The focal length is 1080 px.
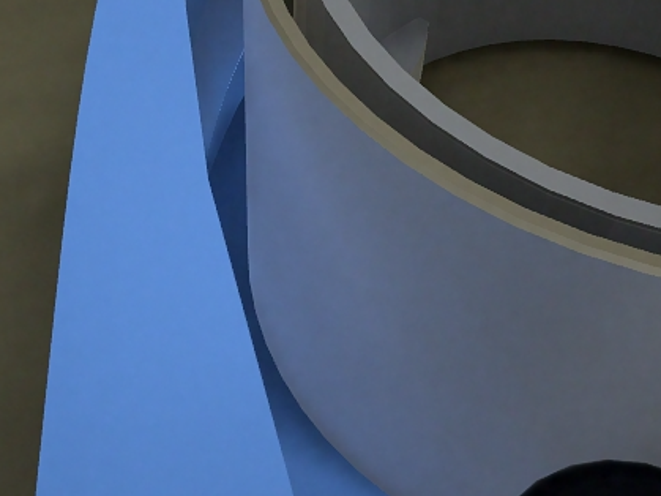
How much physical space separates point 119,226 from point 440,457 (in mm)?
46

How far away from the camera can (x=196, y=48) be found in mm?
104

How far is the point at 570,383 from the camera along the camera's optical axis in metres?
0.082

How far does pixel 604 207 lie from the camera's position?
2.89 inches

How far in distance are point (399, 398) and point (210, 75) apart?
0.127 feet

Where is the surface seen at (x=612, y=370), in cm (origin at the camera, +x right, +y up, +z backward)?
(2.0, -0.9, -7.9)

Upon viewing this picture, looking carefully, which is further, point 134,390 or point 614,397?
point 614,397

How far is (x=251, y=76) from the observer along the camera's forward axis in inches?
3.77

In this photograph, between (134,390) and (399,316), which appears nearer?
(134,390)

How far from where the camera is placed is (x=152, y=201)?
0.067 m

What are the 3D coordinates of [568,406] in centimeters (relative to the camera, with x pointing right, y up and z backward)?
(1.8, -1.2, -8.5)

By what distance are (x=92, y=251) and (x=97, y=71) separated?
0.015m

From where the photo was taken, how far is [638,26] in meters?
0.147

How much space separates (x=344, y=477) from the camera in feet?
0.369

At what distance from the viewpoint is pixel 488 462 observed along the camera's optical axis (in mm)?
96

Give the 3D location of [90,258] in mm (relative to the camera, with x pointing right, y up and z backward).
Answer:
(-14, -1, -65)

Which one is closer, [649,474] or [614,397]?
[649,474]

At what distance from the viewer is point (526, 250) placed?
7.3 cm

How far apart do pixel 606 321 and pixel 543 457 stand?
2.1cm
